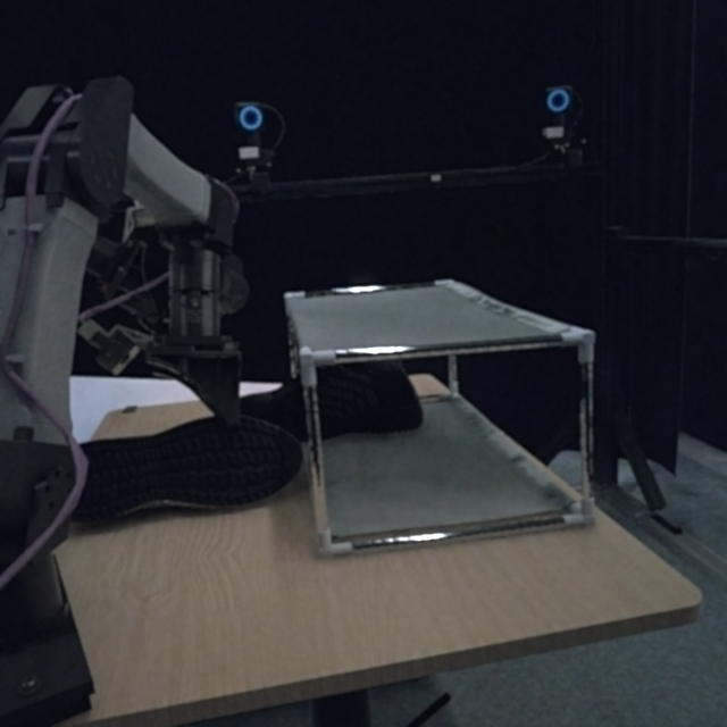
Which is at a greater distance from the camera, the surface at (723, 687) or the black sneaker at (215, 448)?
Answer:
The surface at (723, 687), it's more distant.
Could you estimate how far the surface at (63, 35) is from the camera? I need it in meters.
Answer:
That's 1.85 m.
Does the surface at (133, 61) or the surface at (529, 433) sit farther from the camera?
Answer:
That would be the surface at (529, 433).
What is the depth value of the surface at (495, 8)? I need it in meters.
Answer:
Its depth is about 1.97 m.
What depth would a depth sensor at the camera report for the surface at (507, 91)? I need it in meters.
Answer:
Approximately 2.02 m.
Estimate how far from the lens the surface at (653, 211) is. I need it in meters.
Answer:
1.86 m.
How far apart are the black sneaker at (215, 448) and the surface at (653, 211) in real space, point to point? I need it in meters.
Answer:
Estimated: 1.58 m.
